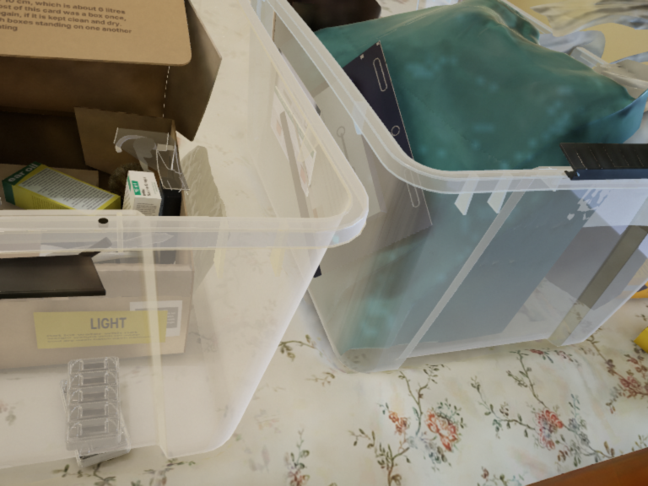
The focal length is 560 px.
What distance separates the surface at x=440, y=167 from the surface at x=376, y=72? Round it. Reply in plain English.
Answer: Roughly 12 centimetres in a straight line.
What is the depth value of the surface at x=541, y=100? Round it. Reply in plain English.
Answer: 46 centimetres or so.
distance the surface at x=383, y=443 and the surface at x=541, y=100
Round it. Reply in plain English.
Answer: Straight line: 32 centimetres.
